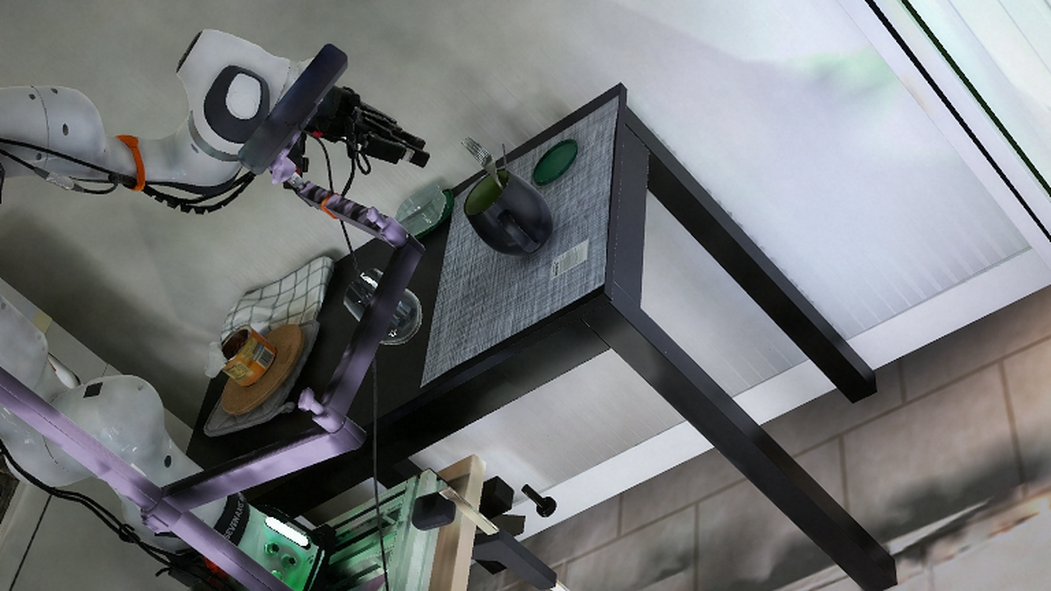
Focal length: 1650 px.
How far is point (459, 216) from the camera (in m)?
2.619
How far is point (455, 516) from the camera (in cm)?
203.7
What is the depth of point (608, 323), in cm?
222.7
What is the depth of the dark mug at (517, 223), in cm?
243.0
